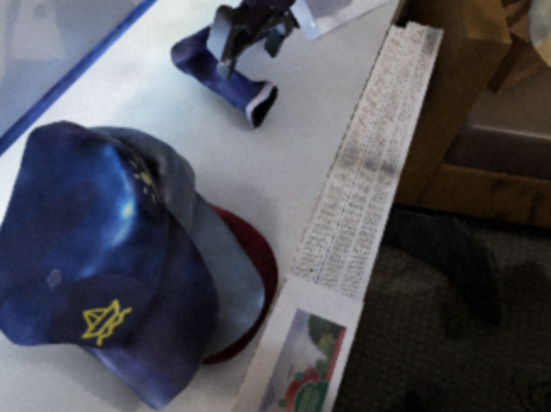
Based on this photo, what's the distance between the dark bent cylinder at [202, 70] and the navy cap at [104, 236] (meters)? Tell me briefly. -> Around 0.375 metres.
Judging by the image, how wide do you think the navy cap at [104, 236] is (meters)? Tell me briefly. -> Maybe 0.207 metres.
distance camera the dark bent cylinder
[meters] Tell me briefly. -> Looks like 0.643 metres.
What's the range from the camera to the navy cap at [104, 236] (meters)? Answer in a sentence. -> The depth is 0.350 metres.
